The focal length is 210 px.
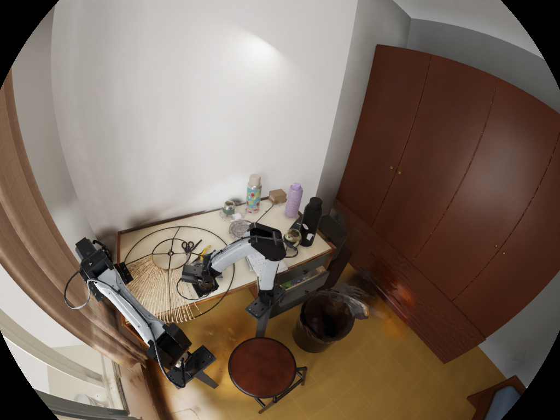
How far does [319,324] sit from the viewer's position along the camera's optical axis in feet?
4.96

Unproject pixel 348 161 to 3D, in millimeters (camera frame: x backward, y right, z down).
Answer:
(-1835, 628, -447)

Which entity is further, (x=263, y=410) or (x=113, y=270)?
(x=263, y=410)

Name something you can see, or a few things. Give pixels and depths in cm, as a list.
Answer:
- desk drawer (292, 292): 115.9 cm
- black thermos (311, 216): 109.0 cm
- colourful thermos (256, 196): 132.8 cm
- stool (274, 366): 87.2 cm
- lined trash bin (334, 322): 149.9 cm
- lilac glitter bottle (293, 195): 131.7 cm

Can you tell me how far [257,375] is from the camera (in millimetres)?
819

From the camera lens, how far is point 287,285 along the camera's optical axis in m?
1.24

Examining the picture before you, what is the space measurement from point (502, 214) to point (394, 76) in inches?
48.07

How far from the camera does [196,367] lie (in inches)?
22.48

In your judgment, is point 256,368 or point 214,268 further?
point 256,368

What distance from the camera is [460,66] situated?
29.50 inches

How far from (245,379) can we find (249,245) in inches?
29.62

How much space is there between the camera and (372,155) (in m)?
1.59

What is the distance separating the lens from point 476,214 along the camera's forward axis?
36.94 inches

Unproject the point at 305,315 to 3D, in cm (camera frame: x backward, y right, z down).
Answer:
(-156.3, 21.3, 86.7)

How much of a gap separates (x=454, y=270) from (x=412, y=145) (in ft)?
3.20

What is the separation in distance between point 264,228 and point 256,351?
73.6 cm

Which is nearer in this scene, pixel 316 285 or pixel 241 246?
pixel 241 246

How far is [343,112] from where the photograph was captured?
1508 mm
